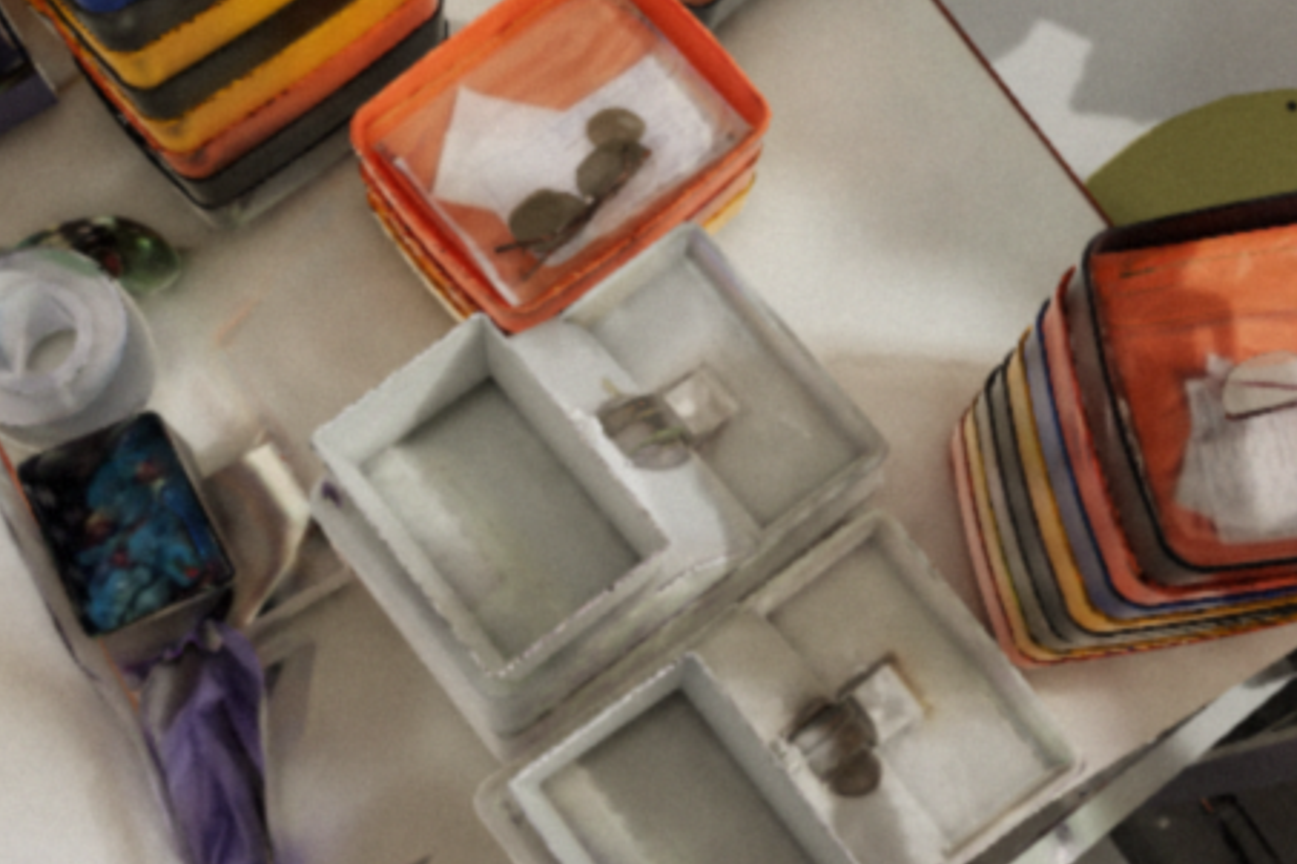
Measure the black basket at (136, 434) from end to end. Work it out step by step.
True size ≈ 10.7 cm
Endpoints: (49, 556), (206, 489)
Apparent size = sqrt((206 - 49)^2 + (556 - 489)^2) = 171 px
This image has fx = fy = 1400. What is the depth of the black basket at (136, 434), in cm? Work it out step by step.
Depth = focal length * true size / apparent size = 1400 * 10.7 / 171 = 87.6 cm
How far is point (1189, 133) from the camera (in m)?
1.57
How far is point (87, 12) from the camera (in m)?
0.76
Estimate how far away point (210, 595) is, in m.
0.91
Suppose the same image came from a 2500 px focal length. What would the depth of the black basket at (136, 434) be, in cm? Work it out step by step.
Depth = focal length * true size / apparent size = 2500 * 10.7 / 171 = 156.4 cm
